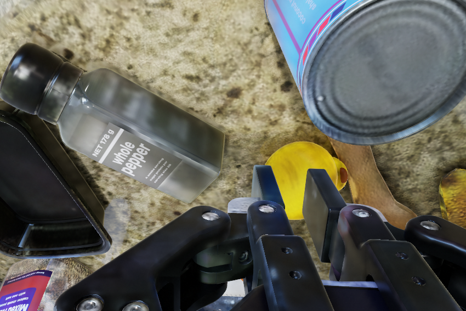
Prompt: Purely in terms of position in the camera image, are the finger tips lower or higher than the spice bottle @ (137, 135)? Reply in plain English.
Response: The finger tips are lower in the camera image.

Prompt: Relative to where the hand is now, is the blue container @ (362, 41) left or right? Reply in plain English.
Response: The lateral correction needed for the blue container is to the right.

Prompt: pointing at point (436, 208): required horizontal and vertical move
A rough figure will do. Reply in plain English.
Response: Centering the claw on point (436, 208) means moving it 19 cm right and 12 cm down.

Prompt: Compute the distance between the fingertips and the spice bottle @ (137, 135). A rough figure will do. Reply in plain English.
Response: The spice bottle @ (137, 135) is located 15 cm from the end effector's fingertips.

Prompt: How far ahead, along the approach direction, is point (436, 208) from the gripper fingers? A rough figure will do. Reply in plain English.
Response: Along the tool axis, point (436, 208) sits beyond the tool tip by 21 cm.

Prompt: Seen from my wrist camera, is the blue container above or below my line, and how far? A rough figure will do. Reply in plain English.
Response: The gripper's vertical error to the blue container, expressed in its own frame, is 6 cm up.

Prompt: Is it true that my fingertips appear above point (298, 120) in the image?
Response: No.

